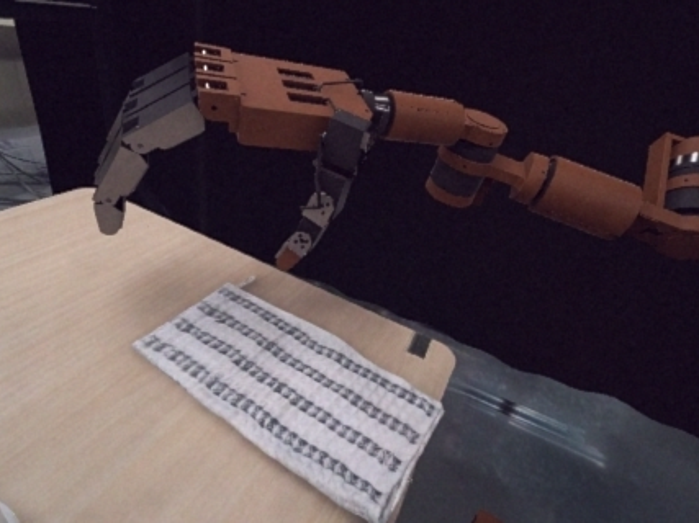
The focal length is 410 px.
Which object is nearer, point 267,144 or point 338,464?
point 338,464

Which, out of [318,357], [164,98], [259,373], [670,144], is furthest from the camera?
[670,144]

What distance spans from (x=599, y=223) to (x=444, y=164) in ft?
0.649

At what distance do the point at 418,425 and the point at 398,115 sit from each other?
12.06 inches

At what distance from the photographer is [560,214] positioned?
0.493 m

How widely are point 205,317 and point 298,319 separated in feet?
0.323

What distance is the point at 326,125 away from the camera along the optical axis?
0.370m

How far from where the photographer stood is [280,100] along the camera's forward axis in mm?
363

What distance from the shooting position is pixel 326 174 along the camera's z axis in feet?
1.196

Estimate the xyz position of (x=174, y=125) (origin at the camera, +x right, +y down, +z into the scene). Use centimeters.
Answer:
(-14.3, -11.1, 34.0)

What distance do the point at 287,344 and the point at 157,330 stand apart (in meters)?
0.128

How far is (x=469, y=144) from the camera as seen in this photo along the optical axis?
0.482m

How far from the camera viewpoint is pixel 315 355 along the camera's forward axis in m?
0.422

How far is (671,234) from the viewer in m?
0.486

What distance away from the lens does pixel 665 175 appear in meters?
0.507

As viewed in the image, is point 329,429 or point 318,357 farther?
point 318,357

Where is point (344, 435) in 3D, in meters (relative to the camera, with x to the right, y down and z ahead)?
(-0.004, 0.149, 0.352)
